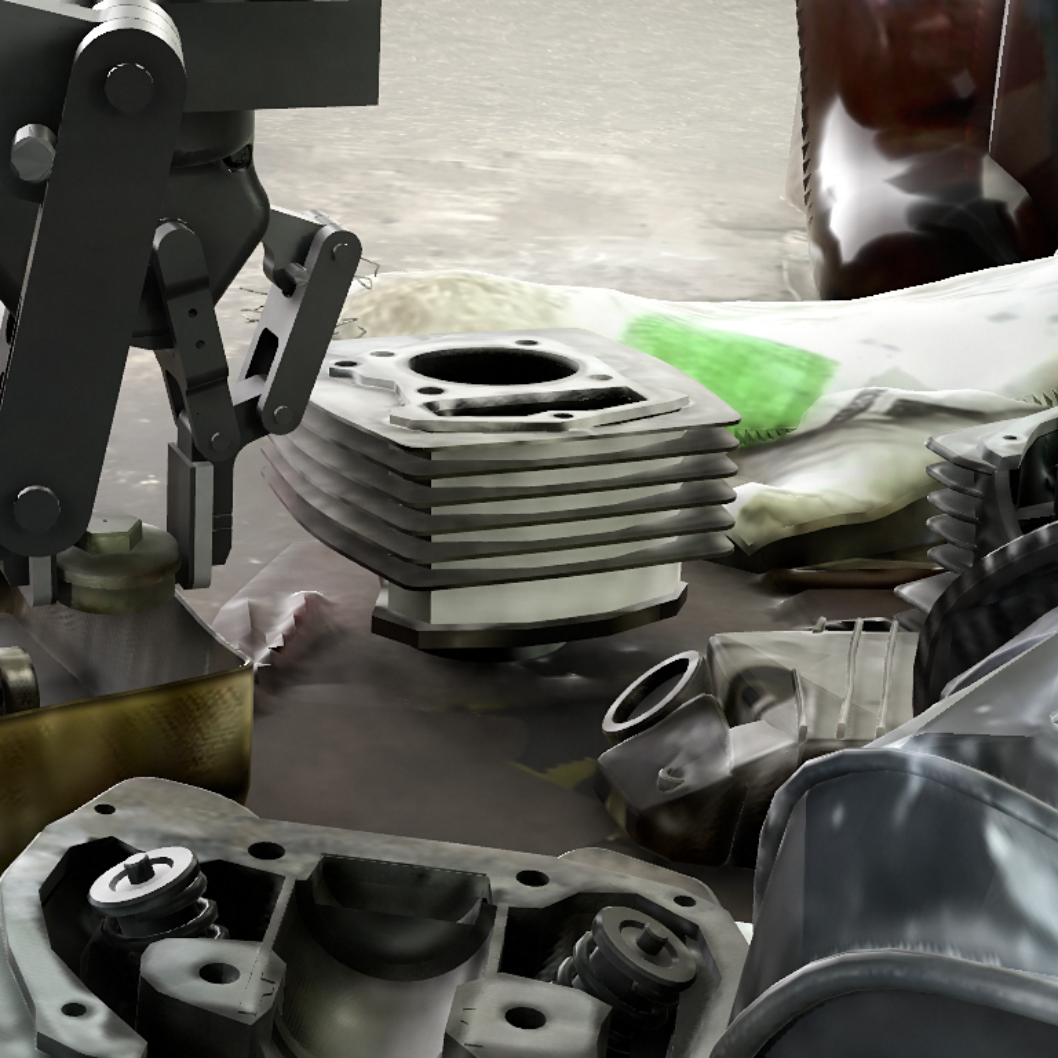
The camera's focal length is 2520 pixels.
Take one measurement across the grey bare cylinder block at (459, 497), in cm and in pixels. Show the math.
Physical size ~ 15.3 cm
Endpoints: (284, 506), (728, 485)
Apparent size = sqrt((728 - 284)**2 + (506 - 485)**2) = 444 px
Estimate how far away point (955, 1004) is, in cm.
31.9
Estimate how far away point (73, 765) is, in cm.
67.4
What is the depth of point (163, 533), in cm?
70.8
